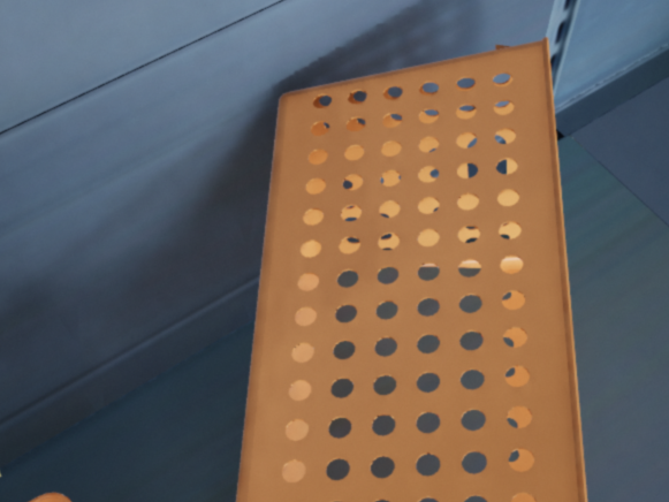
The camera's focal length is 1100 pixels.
ok so the spot at pixel (560, 426) and the spot at pixel (453, 170), which one is further away from the camera in this shot spot at pixel (453, 170)
75 centimeters: is the orange basket at pixel (540, 310) farther than that from the camera? Answer yes or no. No.
How far is the orange basket at pixel (540, 310) located from the spot at pixel (453, 409) (centimetres)? 4.8
